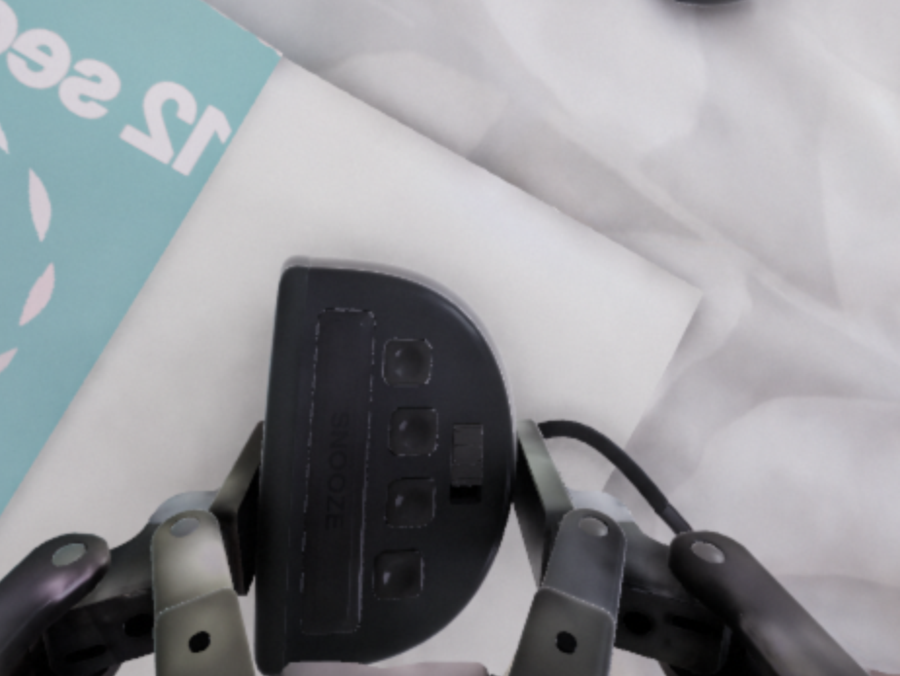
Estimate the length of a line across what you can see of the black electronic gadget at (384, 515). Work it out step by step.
Physical size ≈ 8.8 cm
Edge pixels: (376, 661), (400, 265)
Size in pixels = √((400 − 376)² + (661 − 265)²) = 397 px
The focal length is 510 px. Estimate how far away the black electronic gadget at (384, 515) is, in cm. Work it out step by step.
Distance from the camera = focal length × physical size ÷ size in pixels = 510 × 8.8 ÷ 397 = 11.3 cm
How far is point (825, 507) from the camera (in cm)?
18.9
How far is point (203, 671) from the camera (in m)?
0.067
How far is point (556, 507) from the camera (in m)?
0.106
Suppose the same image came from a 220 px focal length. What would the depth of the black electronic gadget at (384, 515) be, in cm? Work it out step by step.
Distance from the camera = focal length × physical size ÷ size in pixels = 220 × 8.8 ÷ 397 = 4.9 cm
